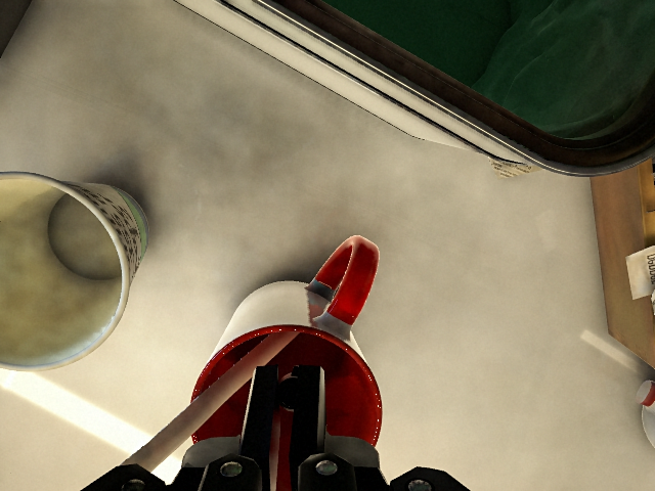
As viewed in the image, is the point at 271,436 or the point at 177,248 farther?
the point at 177,248

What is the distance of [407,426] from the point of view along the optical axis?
0.428 m

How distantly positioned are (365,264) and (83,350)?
0.446ft

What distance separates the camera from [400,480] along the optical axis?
5.03 inches

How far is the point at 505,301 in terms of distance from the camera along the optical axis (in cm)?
41.4

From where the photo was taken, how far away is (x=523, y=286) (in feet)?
1.353

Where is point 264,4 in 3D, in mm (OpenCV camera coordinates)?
(-16, -62, 167)

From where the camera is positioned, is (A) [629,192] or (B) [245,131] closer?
(A) [629,192]

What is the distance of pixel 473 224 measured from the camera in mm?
403

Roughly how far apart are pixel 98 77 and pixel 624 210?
12.12 inches

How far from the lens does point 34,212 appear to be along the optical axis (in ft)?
1.175

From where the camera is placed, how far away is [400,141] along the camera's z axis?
390 millimetres

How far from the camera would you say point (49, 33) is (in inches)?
14.48

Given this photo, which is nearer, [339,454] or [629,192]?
[339,454]

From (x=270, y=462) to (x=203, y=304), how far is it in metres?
0.269

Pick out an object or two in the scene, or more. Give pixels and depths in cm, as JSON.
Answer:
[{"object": "bin", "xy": [337, 67], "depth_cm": 21.6}, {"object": "stirrer", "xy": [192, 416], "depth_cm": 28.7}]

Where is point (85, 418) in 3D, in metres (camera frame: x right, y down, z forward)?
(-0.155, 0.111, 0.415)

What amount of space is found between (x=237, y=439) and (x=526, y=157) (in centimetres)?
10.7
